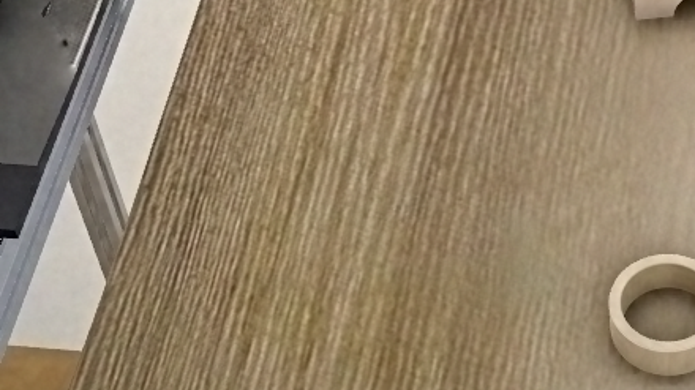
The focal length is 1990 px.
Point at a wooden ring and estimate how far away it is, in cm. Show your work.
Position in the image: (694, 278)
Opposite edges: (667, 254), (667, 375)
Size in the image = 375 - 254 = 121 px
Real size ≈ 4.3 cm
Distance = focal length × real size / size in the image = 1990 × 4.3 / 121 = 70.7 cm
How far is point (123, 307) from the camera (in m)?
0.72
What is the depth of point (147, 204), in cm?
75.7
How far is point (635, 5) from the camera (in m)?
0.80
